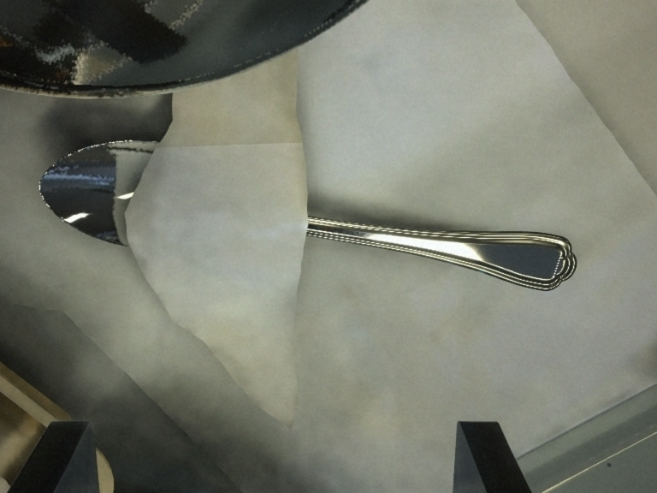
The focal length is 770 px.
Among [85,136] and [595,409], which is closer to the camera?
[85,136]

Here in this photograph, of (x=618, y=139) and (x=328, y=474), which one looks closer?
(x=618, y=139)

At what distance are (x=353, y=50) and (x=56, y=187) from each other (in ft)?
0.324

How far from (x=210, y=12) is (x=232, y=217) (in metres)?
0.137

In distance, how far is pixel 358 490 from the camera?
0.927 feet

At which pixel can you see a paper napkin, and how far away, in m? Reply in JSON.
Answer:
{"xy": [226, 138], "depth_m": 0.230}

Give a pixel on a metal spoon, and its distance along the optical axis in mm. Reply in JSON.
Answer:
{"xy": [523, 267], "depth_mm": 257}

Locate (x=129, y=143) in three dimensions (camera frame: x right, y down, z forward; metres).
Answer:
(-0.060, -0.031, 0.229)

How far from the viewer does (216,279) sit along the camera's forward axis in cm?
24.6

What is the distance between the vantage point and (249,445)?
27.6 cm

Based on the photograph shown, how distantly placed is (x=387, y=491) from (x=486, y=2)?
0.569 ft

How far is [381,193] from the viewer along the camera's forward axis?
249 millimetres

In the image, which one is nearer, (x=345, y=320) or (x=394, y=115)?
(x=394, y=115)

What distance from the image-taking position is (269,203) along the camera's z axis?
0.764 feet

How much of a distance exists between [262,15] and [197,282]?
150 mm

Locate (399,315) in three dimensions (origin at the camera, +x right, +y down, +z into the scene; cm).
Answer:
(2.4, 2.3, 26.2)

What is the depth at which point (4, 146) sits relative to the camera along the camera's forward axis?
0.788 feet

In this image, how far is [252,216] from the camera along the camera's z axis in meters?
0.234

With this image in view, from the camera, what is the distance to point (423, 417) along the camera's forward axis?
0.900 feet
